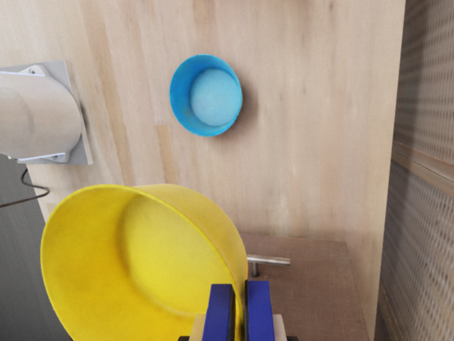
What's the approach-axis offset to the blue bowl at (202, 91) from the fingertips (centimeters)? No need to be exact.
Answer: 32 cm
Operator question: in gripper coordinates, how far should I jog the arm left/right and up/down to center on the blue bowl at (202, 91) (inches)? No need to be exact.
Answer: left: 3 in, then up: 5 in
